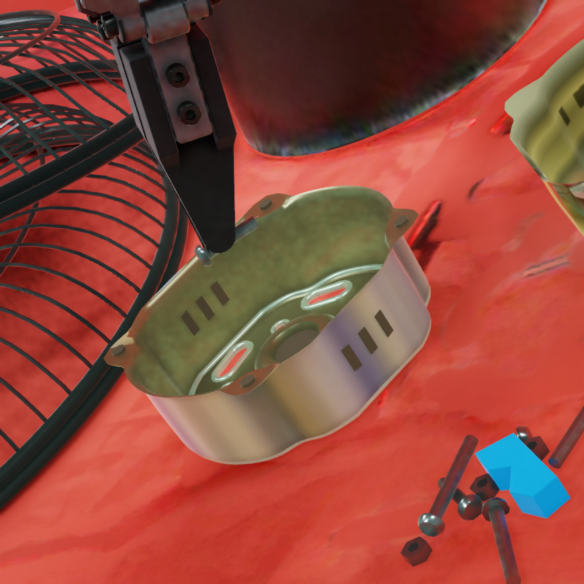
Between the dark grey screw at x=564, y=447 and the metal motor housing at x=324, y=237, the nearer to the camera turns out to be the dark grey screw.
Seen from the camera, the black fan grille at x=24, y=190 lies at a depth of 68.0 centimeters.
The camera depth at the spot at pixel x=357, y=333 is 57.9 centimeters.
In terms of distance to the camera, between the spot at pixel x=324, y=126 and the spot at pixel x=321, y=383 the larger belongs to the spot at pixel x=324, y=126.
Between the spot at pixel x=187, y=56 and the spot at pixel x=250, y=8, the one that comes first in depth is the spot at pixel x=187, y=56.
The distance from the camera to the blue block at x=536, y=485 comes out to 51.1 centimeters.
